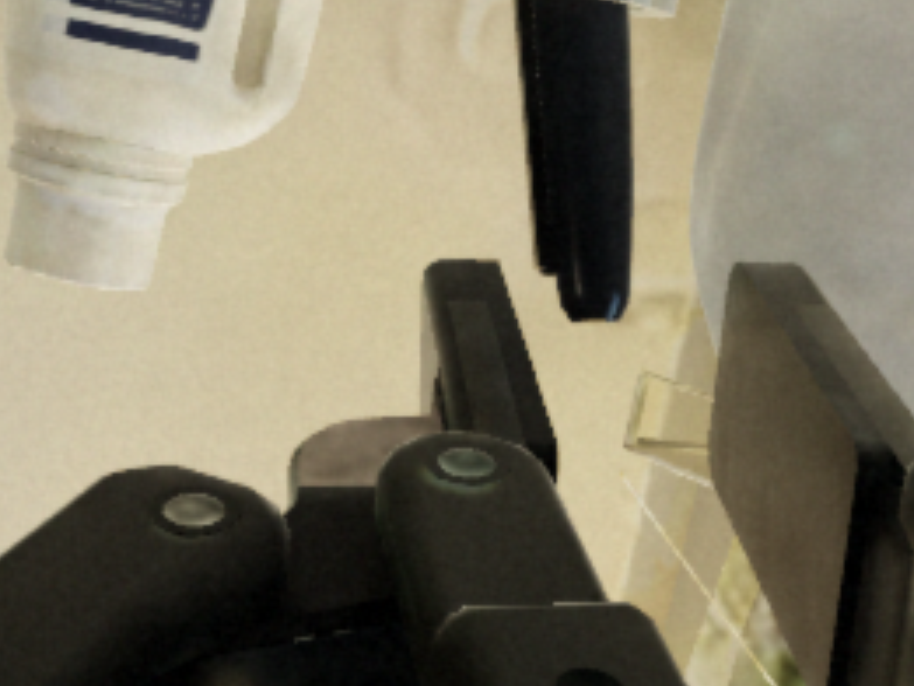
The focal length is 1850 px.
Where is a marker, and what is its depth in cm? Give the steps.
Position in the image: (590, 243)
Opposite edges: (525, 155), (633, 151)
Apparent span = √((633 - 525)² + (155 - 151)²) = 108 px
Actual span ≈ 1.3 cm
Distance = focal length · actual span / apparent span = 1850 · 1.3 / 108 = 22.3 cm
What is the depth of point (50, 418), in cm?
102.0
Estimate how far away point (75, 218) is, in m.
0.72
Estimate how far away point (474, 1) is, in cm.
113.1
